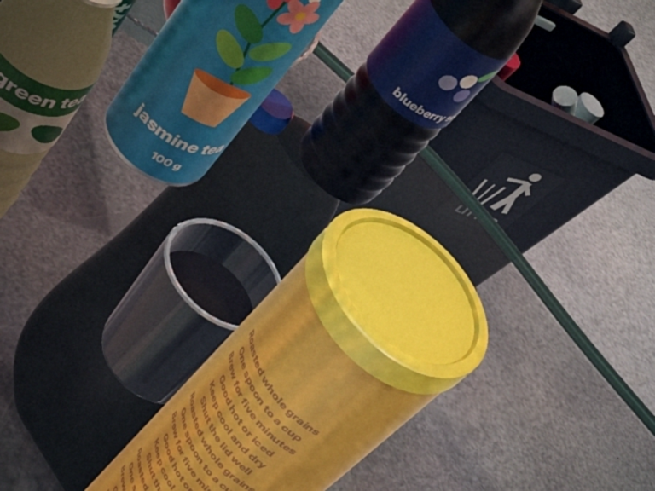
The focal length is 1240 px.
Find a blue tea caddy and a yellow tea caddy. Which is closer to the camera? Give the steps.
Blue tea caddy: at (168, 118), depth ≈ 64.9 cm
Yellow tea caddy: at (276, 402), depth ≈ 41.4 cm
Comparison: 41.4 < 64.9
Answer: yellow tea caddy
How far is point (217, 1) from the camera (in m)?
0.607
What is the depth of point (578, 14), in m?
2.187
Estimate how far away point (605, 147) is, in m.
1.177
